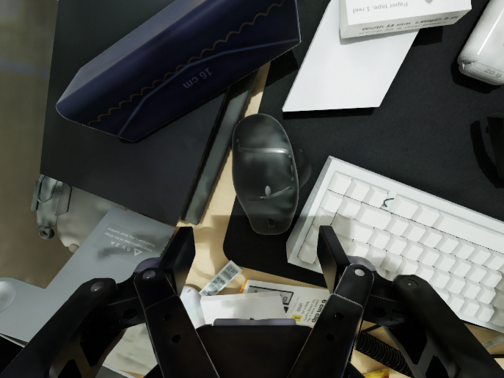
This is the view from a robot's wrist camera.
Operator: what's the forward distance to the white rounded block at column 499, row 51 from the fingertips along the gripper's pointing direction
A rough figure will do.
Robot: It's 3 in.
Operator: Compute the displacement from the fingertips to the dark blue case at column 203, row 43 in the end-effector frame. A rough figure will do.
Robot: 1 in to the left, 4 in up and 1 in forward to reach the dark blue case.
Operator: How far ahead of your fingertips is the spot at column 502, row 197, counting only the way the gripper faces? A rough figure will do.
Robot: Roughly 4 in ahead of the tips.
Operator: How much more forward travel do the fingers need to be level with the spot at column 330, row 11? A rough figure will do.
Robot: Roughly 3 in ahead of the tips.
Operator: What lateral correction lines the TCP up with the white rounded block? A rough figure will do.
Robot: Close to 7 in to the right.
